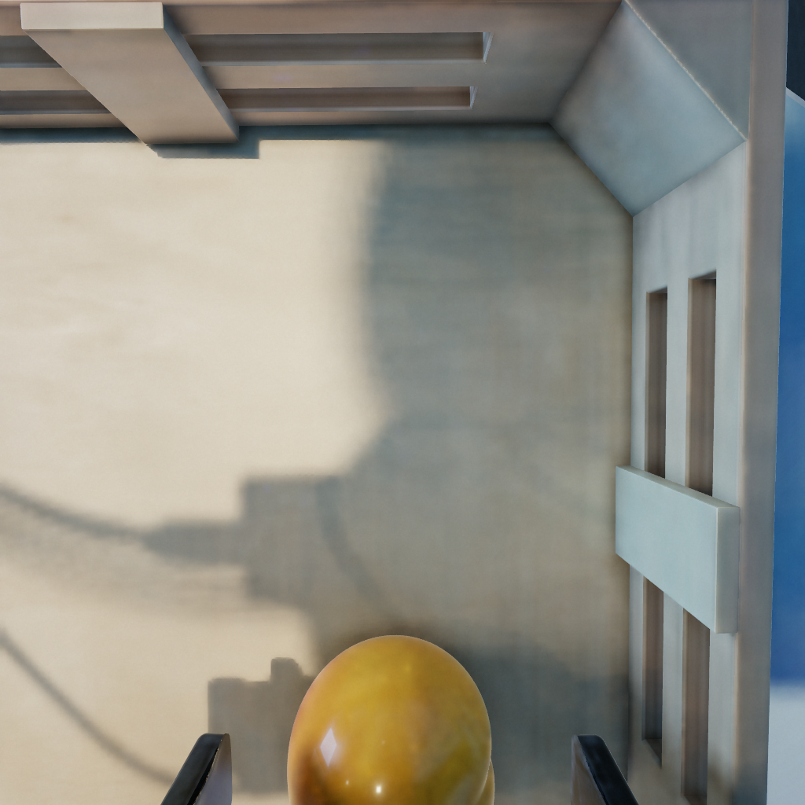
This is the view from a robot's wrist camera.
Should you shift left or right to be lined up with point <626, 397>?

right

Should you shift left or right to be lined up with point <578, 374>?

right

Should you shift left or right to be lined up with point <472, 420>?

right

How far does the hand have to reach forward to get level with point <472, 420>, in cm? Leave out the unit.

3.1

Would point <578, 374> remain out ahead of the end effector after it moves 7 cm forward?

No.

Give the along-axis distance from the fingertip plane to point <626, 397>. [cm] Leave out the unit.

3.2

